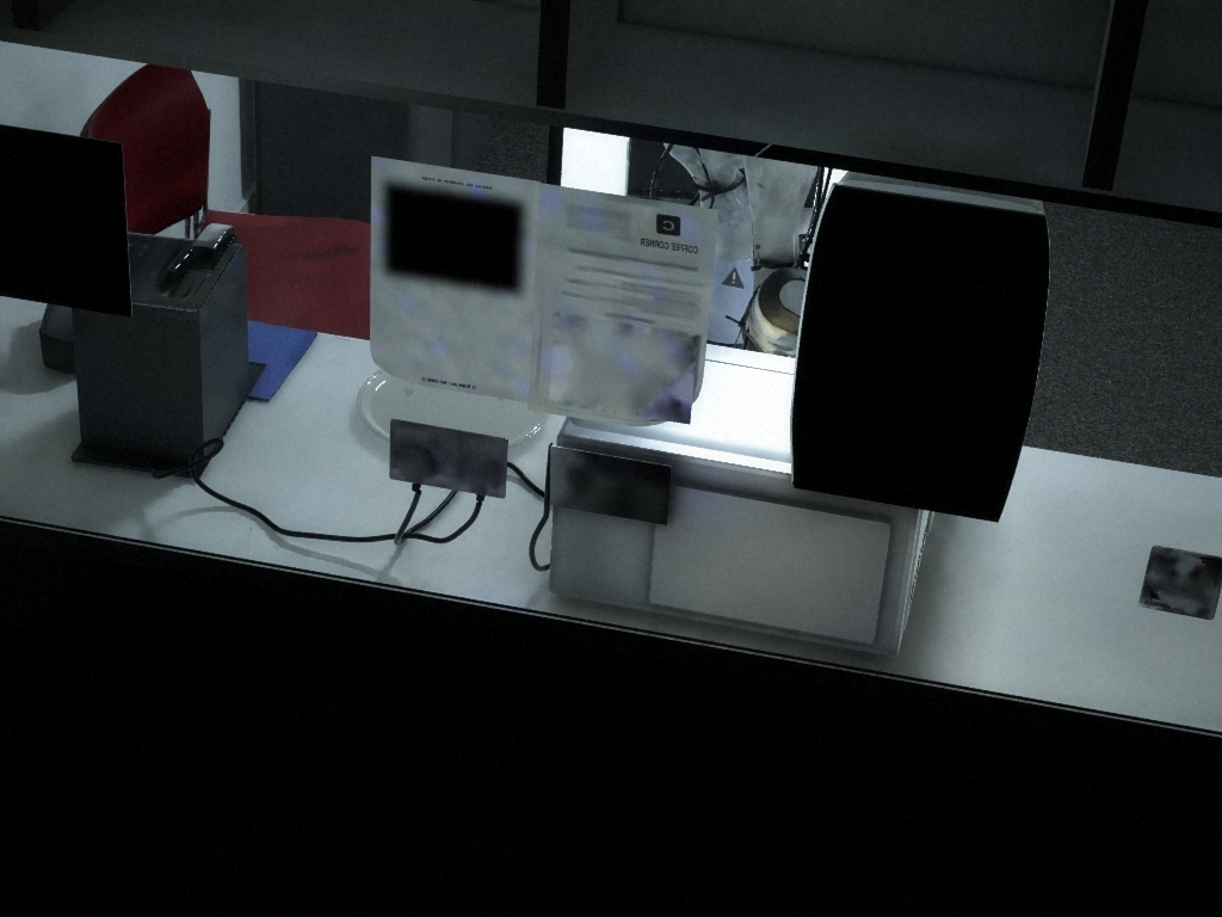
<question>Next, the distance between the power cord at (204,445) and the blue mat at (275,338).</question>
<answer>Measured in 3D, the distance from the power cord at (204,445) to the blue mat at (275,338) is 1.4 ft.</answer>
<question>wondering how long the dark rectangular panel at (579,480) is</question>
<answer>Tip to tip, the dark rectangular panel at (579,480) measures about 0.5 ft.</answer>
